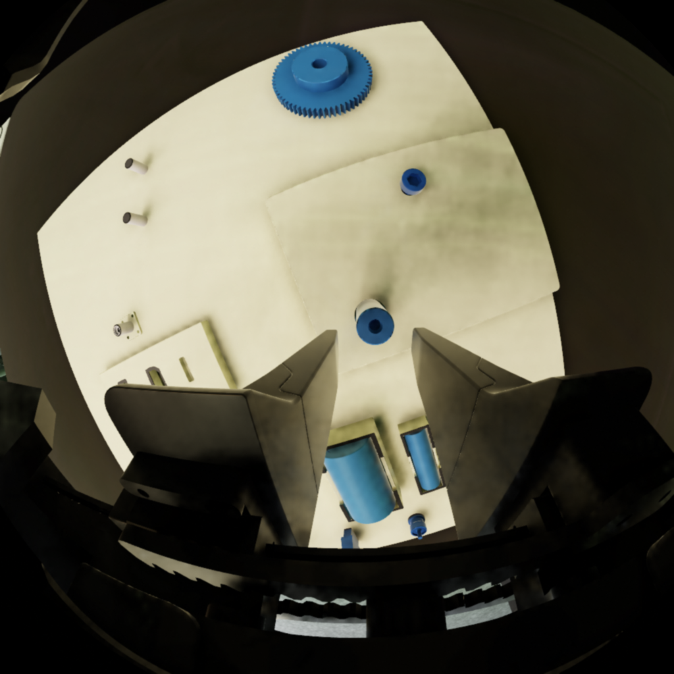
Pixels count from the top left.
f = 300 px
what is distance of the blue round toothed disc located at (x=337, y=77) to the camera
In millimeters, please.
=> 123
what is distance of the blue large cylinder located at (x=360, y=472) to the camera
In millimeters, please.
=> 156
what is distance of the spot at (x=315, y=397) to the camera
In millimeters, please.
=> 71
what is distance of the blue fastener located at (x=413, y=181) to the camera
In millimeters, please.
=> 131
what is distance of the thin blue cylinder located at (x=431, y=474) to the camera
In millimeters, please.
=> 174
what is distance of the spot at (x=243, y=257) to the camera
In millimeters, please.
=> 167
